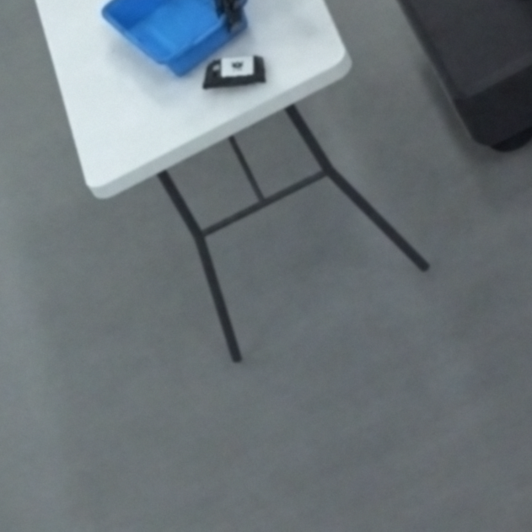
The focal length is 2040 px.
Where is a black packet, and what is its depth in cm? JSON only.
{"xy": [239, 67], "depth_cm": 418.3}
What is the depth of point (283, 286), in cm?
483.9
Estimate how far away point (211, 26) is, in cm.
427.2
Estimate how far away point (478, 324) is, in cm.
445.3
